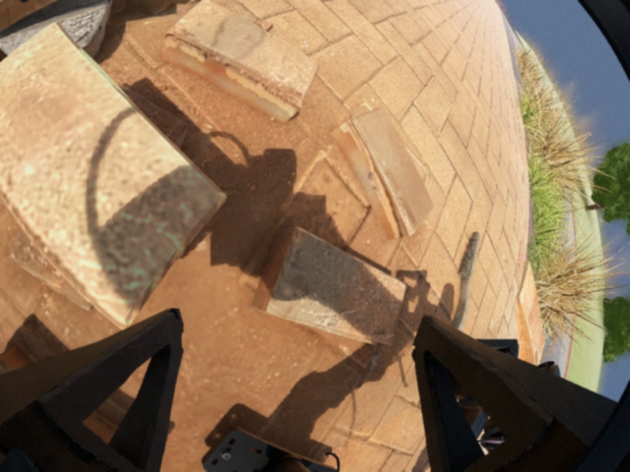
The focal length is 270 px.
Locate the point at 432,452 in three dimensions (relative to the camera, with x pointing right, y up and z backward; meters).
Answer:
(0.039, -0.072, -0.064)

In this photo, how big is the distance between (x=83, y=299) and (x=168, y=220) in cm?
13.6

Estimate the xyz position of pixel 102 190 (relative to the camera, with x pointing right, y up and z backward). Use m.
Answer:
(-0.109, 0.023, -0.108)

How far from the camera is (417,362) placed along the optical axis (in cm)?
8.9

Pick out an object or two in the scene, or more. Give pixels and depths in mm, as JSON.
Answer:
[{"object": "grey wire brush", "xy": [463, 274], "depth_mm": 548}]

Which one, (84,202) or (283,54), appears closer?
(84,202)

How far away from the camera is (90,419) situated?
163 millimetres

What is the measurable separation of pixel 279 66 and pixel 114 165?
263mm

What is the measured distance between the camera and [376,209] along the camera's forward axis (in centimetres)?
41.8

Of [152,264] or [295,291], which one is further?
[295,291]

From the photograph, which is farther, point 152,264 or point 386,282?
point 386,282

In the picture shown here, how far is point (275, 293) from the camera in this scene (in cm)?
26.6

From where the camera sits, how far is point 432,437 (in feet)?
0.219

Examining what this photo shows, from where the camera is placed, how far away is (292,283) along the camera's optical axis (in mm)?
276

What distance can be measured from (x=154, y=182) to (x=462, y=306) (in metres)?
0.617

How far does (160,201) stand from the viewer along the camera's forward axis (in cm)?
12.6

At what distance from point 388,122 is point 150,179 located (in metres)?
0.377

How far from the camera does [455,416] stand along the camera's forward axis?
6.8 cm
